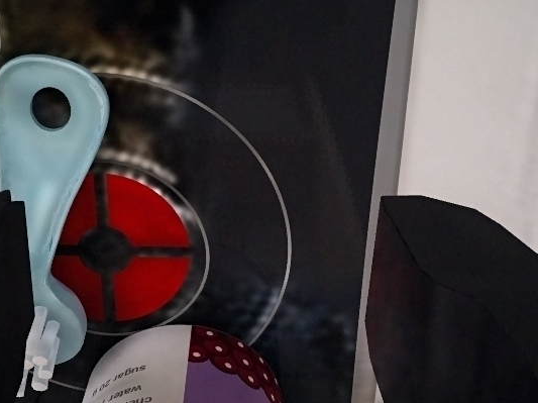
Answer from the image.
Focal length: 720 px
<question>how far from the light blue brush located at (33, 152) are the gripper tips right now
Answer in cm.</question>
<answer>Something like 10.4 cm.</answer>
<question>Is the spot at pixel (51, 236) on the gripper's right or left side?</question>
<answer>Going by the photo, left.</answer>
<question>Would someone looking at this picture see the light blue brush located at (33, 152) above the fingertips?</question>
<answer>Yes.</answer>
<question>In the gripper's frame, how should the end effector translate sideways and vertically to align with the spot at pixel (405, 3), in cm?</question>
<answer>Go 5.0 cm to the right and 2.6 cm up.</answer>
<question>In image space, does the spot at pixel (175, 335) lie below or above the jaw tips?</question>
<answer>The spot at pixel (175, 335) appears below the jaw tips in the photo.</answer>
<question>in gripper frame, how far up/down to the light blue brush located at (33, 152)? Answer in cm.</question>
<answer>Move 1.3 cm down.</answer>
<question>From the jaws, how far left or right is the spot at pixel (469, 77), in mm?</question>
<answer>Looks like 71 mm to the right.</answer>
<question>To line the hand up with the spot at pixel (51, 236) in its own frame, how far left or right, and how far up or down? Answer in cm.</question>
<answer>In the gripper's own frame, pointing the fingers straight at the spot at pixel (51, 236) calls for a shift of 4.3 cm to the left and 3.6 cm down.</answer>
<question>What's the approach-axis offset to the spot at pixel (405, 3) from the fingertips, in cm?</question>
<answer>Something like 9.1 cm.</answer>
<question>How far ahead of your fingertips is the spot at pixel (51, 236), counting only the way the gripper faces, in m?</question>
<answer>Still 0.086 m.</answer>
